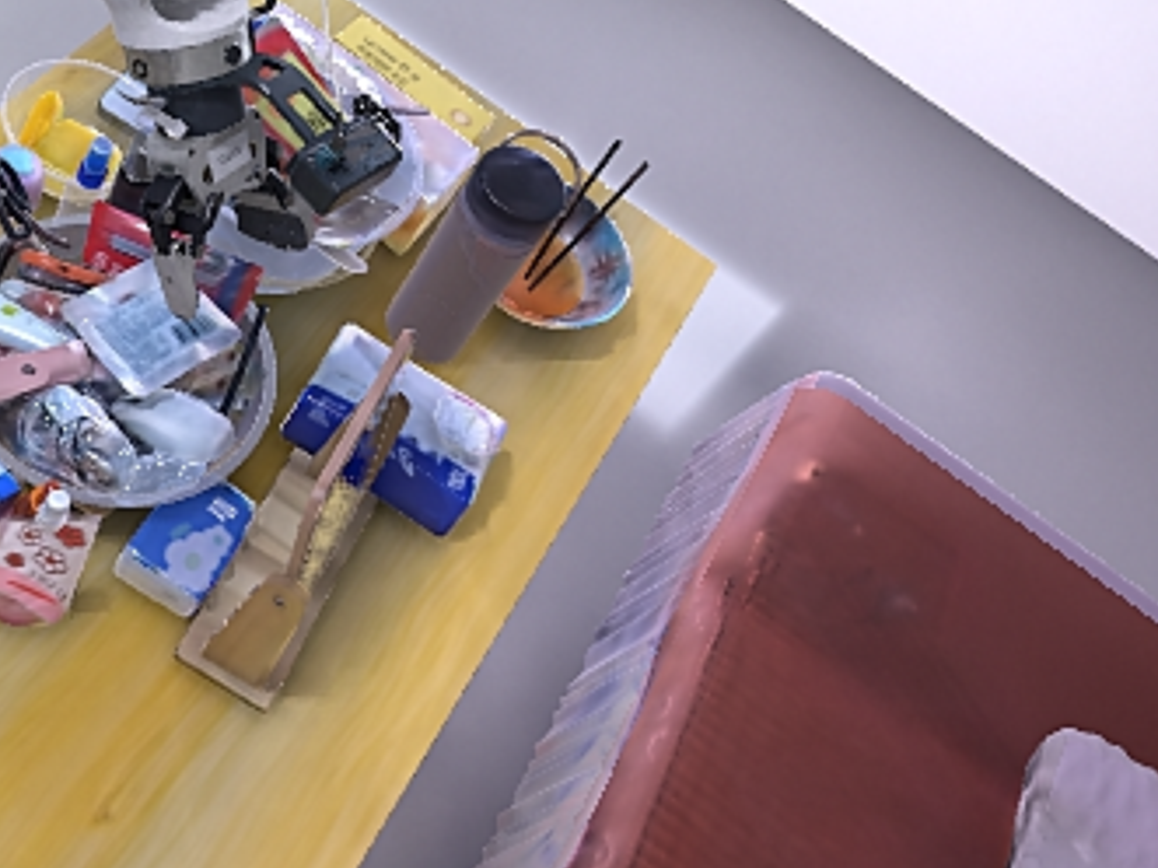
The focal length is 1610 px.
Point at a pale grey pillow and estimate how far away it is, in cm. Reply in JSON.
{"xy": [1093, 866], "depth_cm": 153.0}
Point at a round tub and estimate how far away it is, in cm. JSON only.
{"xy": [260, 404], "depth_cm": 123.1}
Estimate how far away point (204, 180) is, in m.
0.976
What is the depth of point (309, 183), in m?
0.927
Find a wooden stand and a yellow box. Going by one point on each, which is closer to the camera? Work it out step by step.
Wooden stand: pixel (313, 509), depth ≈ 100.0 cm
Yellow box: pixel (365, 40), depth ≈ 150.0 cm
Compare the depths: 100.0 < 150.0
Closer to the camera: wooden stand
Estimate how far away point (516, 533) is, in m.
1.321
